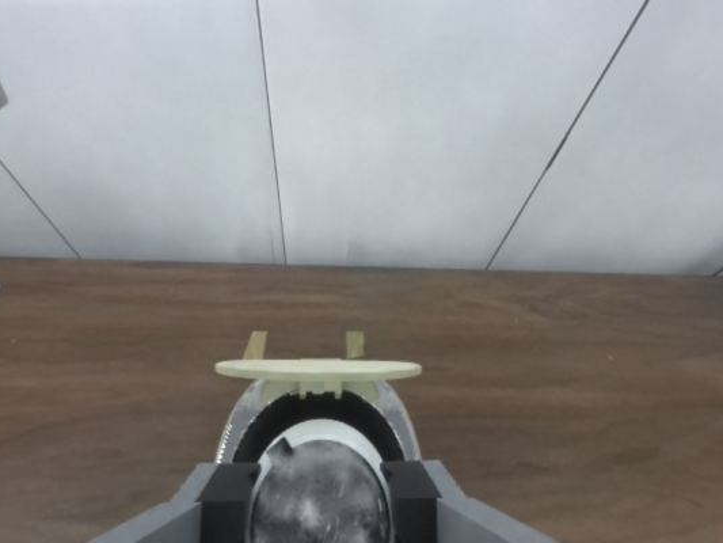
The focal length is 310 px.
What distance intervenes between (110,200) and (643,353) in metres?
0.818

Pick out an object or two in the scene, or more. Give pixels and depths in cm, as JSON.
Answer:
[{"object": "cream colored bin", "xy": [324, 376], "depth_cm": 10.7}]

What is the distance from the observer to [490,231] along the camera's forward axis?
556mm

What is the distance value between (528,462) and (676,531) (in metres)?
0.129

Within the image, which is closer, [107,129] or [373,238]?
[107,129]

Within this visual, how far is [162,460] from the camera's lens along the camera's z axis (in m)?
0.287

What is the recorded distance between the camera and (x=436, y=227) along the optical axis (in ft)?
1.804

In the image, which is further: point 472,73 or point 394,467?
point 472,73

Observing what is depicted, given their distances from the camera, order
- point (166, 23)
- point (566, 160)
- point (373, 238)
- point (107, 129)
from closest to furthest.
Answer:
point (166, 23) → point (107, 129) → point (566, 160) → point (373, 238)

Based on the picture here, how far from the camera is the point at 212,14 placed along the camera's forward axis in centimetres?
32.1

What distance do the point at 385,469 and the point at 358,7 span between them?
0.415m

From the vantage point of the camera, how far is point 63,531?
243 millimetres

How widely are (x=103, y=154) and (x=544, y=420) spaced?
26.47 inches

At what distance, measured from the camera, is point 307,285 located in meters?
0.455

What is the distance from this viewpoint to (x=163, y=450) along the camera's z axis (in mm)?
293

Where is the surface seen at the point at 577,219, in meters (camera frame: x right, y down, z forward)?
(0.345, -0.085, 0.534)

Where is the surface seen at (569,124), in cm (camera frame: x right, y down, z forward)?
(26.4, -19.0, 42.4)

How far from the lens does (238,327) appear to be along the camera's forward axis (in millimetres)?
394
